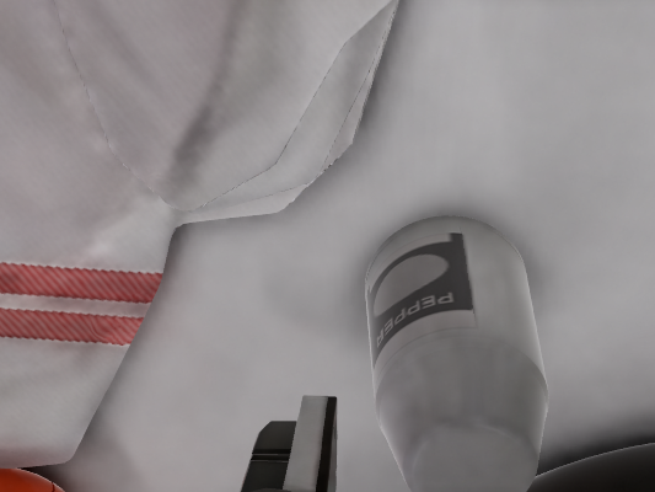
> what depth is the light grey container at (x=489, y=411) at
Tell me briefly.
169 mm.
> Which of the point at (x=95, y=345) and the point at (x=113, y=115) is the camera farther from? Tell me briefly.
Looks like the point at (x=95, y=345).
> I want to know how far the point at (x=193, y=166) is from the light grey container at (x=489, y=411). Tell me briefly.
~92 mm
